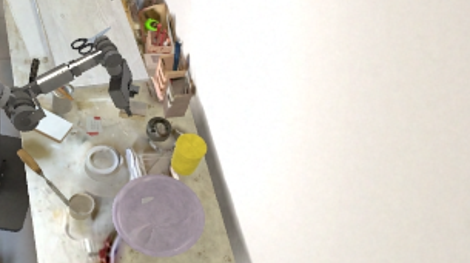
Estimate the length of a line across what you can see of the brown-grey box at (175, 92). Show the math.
Actual span ≈ 15.0 cm
Edges: (174, 77), (179, 116)
Apparent span = √((179 − 174)² + (116 − 77)²) = 39 px
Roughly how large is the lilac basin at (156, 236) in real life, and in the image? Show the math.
Actual span ≈ 29.1 cm
Edges: (112, 215), (204, 215)
Apparent span = 204 − 112 = 92 px
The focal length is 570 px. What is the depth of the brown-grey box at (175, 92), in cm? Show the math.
Distance from the camera = focal length × actual span / apparent span = 570 × 15.0 / 39 = 219.2 cm
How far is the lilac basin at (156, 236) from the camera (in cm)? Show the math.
Distance from the camera = focal length × actual span / apparent span = 570 × 29.1 / 92 = 180.3 cm
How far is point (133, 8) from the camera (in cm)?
238.7
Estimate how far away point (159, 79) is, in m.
2.176
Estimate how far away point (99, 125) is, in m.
2.026
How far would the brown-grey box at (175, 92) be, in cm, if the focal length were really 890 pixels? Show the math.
Distance from the camera = focal length × actual span / apparent span = 890 × 15.0 / 39 = 342.3 cm
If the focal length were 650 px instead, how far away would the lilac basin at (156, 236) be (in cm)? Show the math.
Distance from the camera = focal length × actual span / apparent span = 650 × 29.1 / 92 = 205.6 cm
